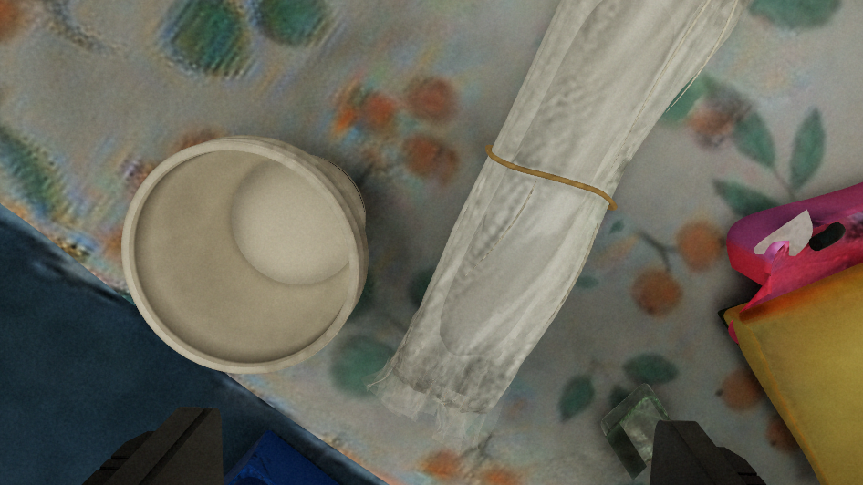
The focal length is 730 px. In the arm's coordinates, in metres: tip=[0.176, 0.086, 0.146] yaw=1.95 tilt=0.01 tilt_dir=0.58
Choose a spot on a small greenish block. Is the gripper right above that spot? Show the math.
Small greenish block: pixel (636, 422)
Where the gripper would land: (447, 279)
Offset right in the image ~ 0.088 m
Offset up in the image ~ -0.067 m
Image right, in the arm's axes = (cos(yaw), sin(yaw)) = (cos(1.95), sin(1.95)) = (-0.370, 0.929)
Image up, in the arm's axes = (-sin(yaw), cos(yaw)) = (-0.929, -0.370)
Move = offset right * image right + offset up * image up = 0.088 * (-0.370, 0.929) + (-0.067) * (-0.929, -0.370) = (0.030, 0.107) m
Target = tip + move = (0.176, 0.086) + (0.030, 0.107) = (0.206, 0.193) m
Distance to move = sqrt(0.030**2 + 0.107**2) = 0.111 m
Lined up (within 0.02 m)? 0.111 >= 0.02, so no
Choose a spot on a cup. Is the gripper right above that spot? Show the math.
Cup: pixel (275, 244)
Where the gripper would land: (447, 279)
Offset right in the image ~ -0.073 m
Offset up in the image ~ 0.009 m
Image right, in the arm's axes = (cos(yaw), sin(yaw)) = (cos(1.95), sin(1.95)) = (-0.370, 0.929)
Image up, in the arm's axes = (-sin(yaw), cos(yaw)) = (-0.929, -0.370)
Move = offset right * image right + offset up * image up = -0.073 * (-0.370, 0.929) + 0.009 * (-0.929, -0.370) = (0.019, -0.071) m
Target = tip + move = (0.176, 0.086) + (0.019, -0.071) = (0.195, 0.015) m
Distance to move = sqrt(0.019**2 + (-0.071)**2) = 0.073 m
Lined up (within 0.02 m)? 0.073 >= 0.02, so no
